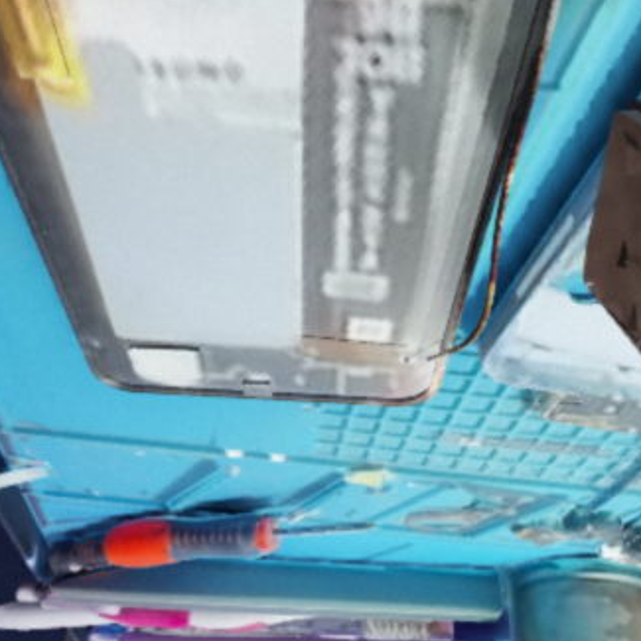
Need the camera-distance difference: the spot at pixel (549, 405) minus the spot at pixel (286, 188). I'd say 5.9 cm.
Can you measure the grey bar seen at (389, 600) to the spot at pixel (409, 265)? Best guess: 18.2 cm.
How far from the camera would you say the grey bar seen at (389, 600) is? About 25.2 cm.
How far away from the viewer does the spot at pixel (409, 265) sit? Roughly 10.3 cm from the viewpoint.
